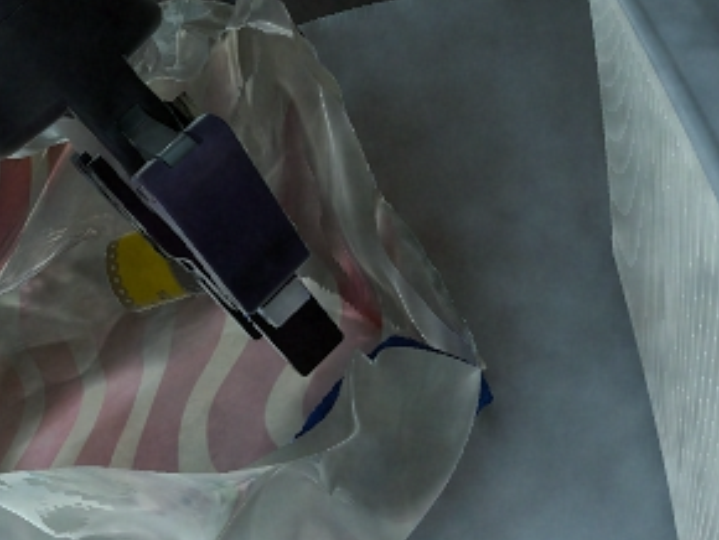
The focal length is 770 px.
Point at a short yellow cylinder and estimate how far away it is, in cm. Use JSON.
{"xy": [140, 276], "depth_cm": 42.2}
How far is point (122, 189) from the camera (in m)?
0.230
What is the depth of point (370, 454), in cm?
23.5
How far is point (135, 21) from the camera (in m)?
0.206
